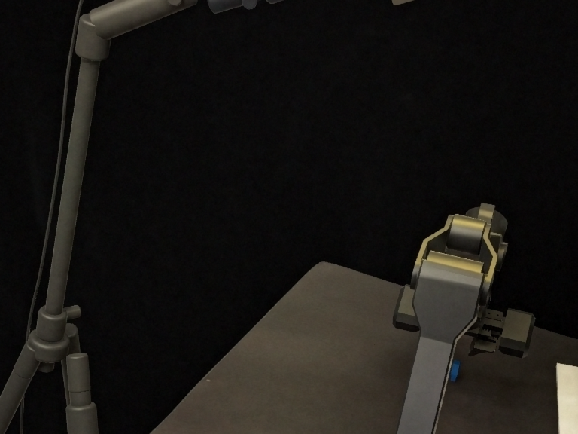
Q: Give the depth of the light stand at (121, 15) relative to the camera. Reply in plain English.
A: The depth of the light stand at (121, 15) is 4.8 ft.
Q: If I'm looking through this camera, how far away is the spot at (34, 143)? Reply in plain English.
A: The camera sees the spot at (34, 143) at a depth of 9.1 ft.
Q: Estimate how far from the lens the spot at (488, 126) is. Reply in plain English.
A: The scene depth at the spot at (488, 126) is 7.7 ft.
Q: Does the spot at (59, 77) lie beyond 4.6 ft of the camera?
A: yes
Q: Checking: how far is the spot at (68, 179) from my camera right now? Reply in plain English.
A: The camera sees the spot at (68, 179) at a depth of 5.1 ft.
